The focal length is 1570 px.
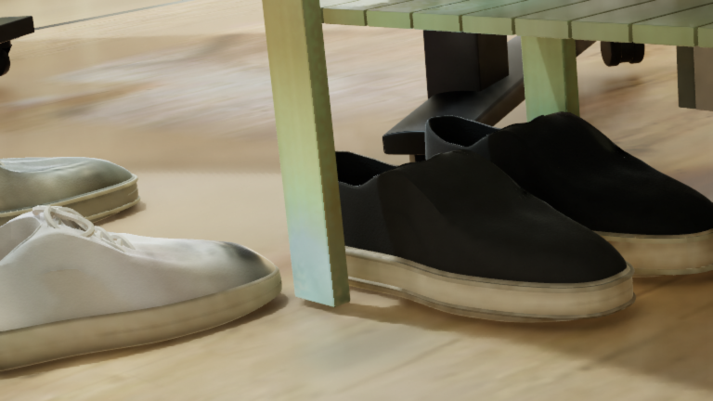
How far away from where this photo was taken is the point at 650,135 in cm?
162.5

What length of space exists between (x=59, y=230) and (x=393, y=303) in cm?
25.0

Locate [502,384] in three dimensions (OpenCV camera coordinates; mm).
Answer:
(92, 116, 988)

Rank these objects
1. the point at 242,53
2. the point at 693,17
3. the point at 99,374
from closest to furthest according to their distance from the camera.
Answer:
the point at 693,17 → the point at 99,374 → the point at 242,53

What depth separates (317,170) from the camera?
1.13 meters

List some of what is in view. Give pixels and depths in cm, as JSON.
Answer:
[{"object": "black shoe", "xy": [511, 248], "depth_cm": 109.4}]

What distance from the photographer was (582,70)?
202.8 cm

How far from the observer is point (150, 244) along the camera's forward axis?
3.858ft

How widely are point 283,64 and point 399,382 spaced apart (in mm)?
261

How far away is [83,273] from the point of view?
1.10 meters

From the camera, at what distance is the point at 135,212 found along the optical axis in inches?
59.65

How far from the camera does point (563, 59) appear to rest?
1.29m

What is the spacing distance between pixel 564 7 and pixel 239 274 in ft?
1.06

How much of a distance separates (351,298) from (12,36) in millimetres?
1269

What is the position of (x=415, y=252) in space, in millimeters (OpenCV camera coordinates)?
(43, 38, 1150)

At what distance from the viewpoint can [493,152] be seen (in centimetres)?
124.6

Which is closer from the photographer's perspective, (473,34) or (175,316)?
(175,316)

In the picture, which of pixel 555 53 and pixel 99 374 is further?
pixel 555 53
